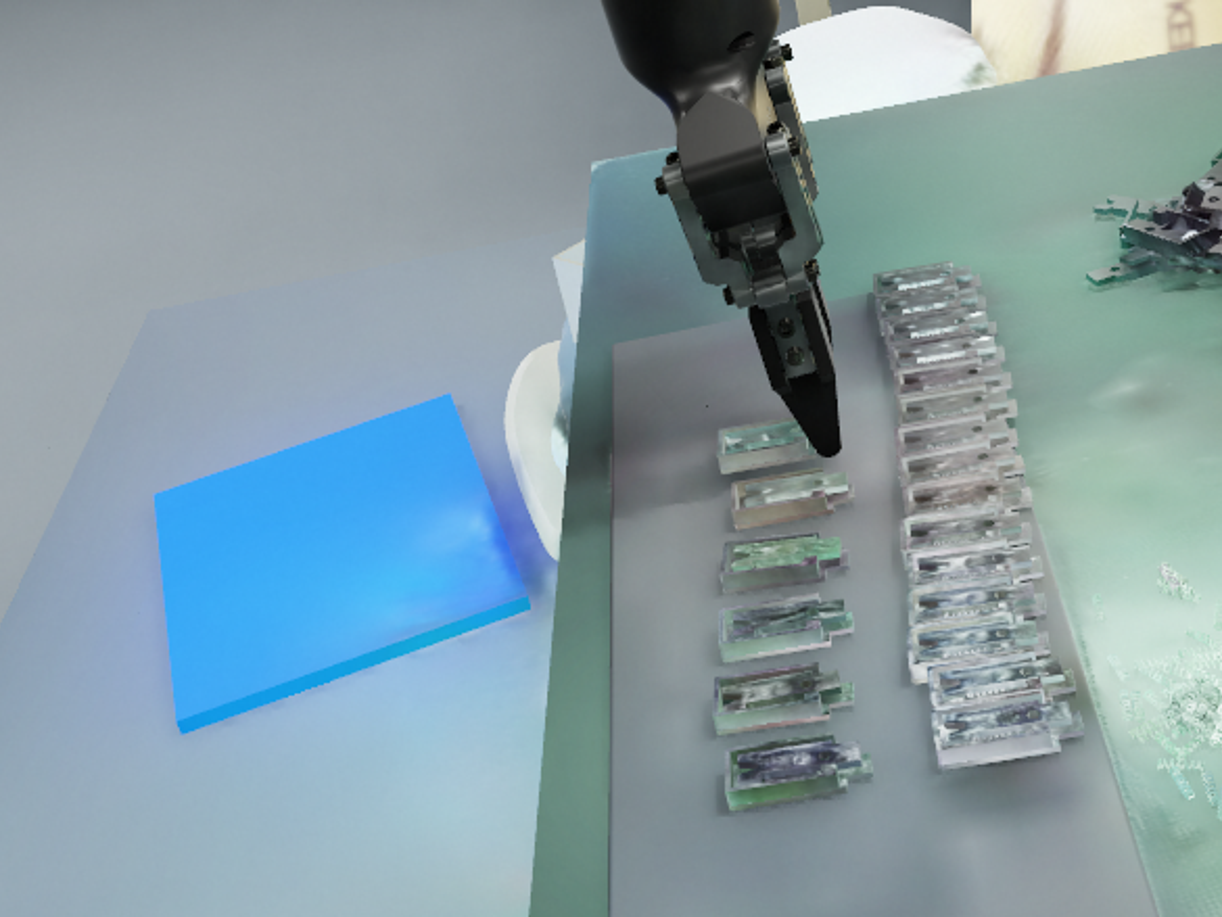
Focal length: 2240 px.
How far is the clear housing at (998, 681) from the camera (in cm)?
60.7
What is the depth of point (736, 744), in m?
0.604
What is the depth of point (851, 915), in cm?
53.7
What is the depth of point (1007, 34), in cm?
208.1
